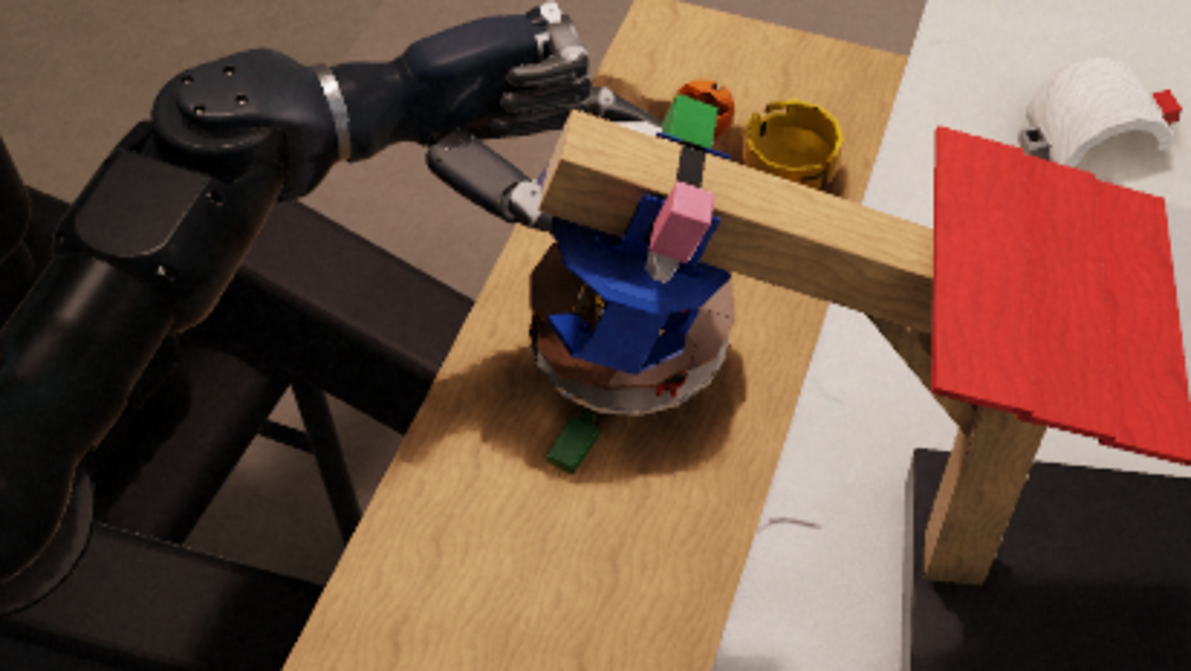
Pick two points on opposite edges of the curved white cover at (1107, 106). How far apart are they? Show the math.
True size ≈ 10.0 cm
Opposite edges: (1029, 122), (1173, 94)
Apparent size = √((1173 − 1029)² + (122 − 94)²) = 147 px
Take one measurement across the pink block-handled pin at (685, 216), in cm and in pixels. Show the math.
True size ≈ 2.9 cm
Opposite edges: (665, 257), (700, 188)
Apparent size = √((700 − 665)² + (257 − 188)²) = 77 px
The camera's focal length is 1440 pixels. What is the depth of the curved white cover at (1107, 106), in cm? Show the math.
Distance from the camera = focal length × true size ÷ apparent size = 1440 × 10.0 ÷ 147 = 98.0 cm
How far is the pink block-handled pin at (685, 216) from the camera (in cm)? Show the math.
Distance from the camera = focal length × true size ÷ apparent size = 1440 × 2.9 ÷ 77 = 54.2 cm
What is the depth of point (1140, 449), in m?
0.529
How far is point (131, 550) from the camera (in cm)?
96.4
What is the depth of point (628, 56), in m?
1.155
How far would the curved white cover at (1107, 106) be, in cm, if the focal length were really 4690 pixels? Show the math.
Distance from the camera = focal length × true size ÷ apparent size = 4690 × 10.0 ÷ 147 = 319.0 cm
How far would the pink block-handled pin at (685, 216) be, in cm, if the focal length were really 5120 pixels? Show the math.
Distance from the camera = focal length × true size ÷ apparent size = 5120 × 2.9 ÷ 77 = 192.8 cm
